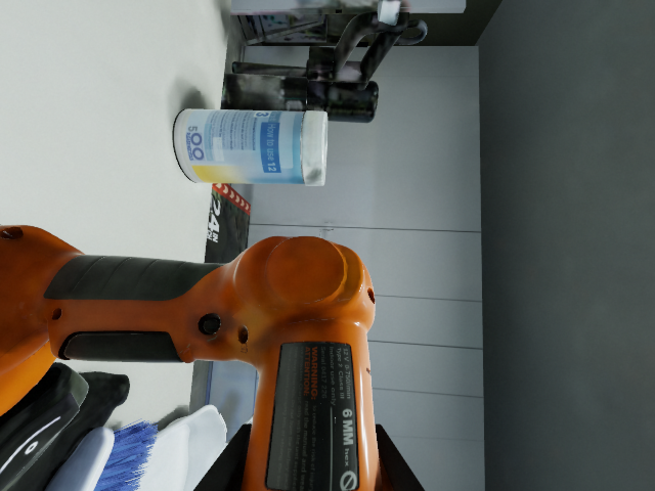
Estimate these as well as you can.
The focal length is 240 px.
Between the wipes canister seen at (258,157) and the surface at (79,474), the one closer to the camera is the surface at (79,474).
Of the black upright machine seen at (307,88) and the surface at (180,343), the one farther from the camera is the black upright machine seen at (307,88).
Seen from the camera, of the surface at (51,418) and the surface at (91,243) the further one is the surface at (91,243).
